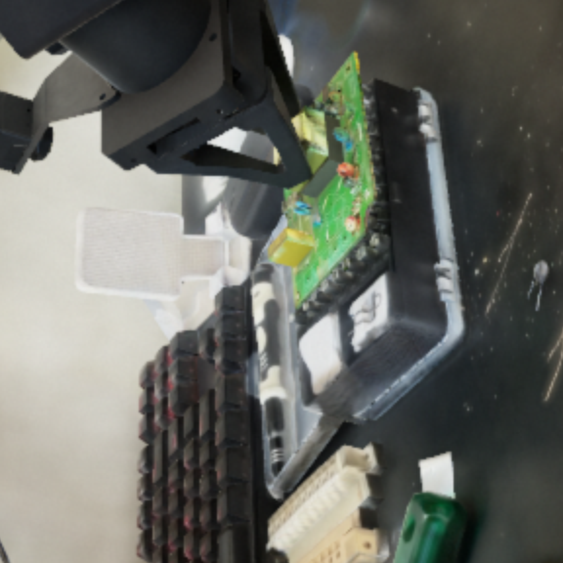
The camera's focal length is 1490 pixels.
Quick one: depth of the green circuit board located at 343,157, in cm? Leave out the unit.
69.0
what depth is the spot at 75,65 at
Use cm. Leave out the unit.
65.9
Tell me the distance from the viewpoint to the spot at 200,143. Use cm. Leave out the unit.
63.7
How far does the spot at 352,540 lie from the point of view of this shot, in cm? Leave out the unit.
71.4
